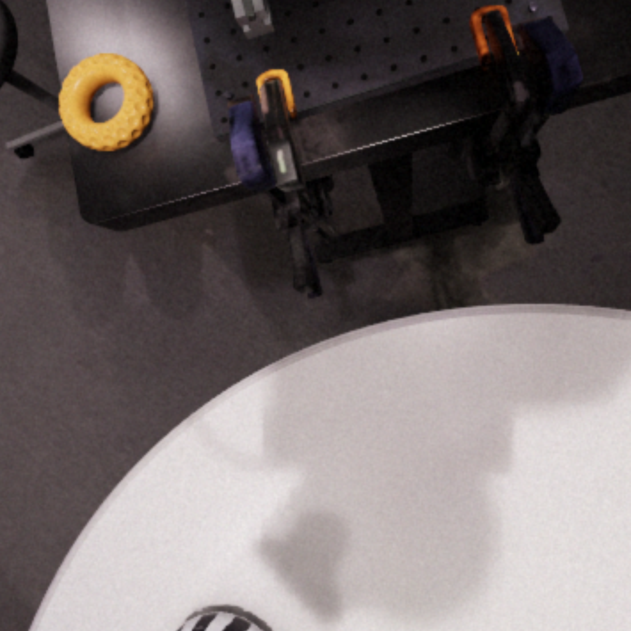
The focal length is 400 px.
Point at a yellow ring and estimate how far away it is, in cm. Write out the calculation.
Pixel: (118, 68)
Endpoints: (72, 136), (140, 68)
Size in pixels = √((140 − 72)² + (136 − 68)²) = 96 px
Actual size ≈ 8.7 cm
Distance from the camera = focal length × actual size ÷ size in pixels = 400 × 8.7 ÷ 96 = 36.2 cm
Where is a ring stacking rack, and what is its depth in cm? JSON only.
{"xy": [208, 626], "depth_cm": 30.2}
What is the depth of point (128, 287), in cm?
152.2
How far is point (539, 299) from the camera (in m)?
1.330
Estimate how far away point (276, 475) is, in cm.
32.6
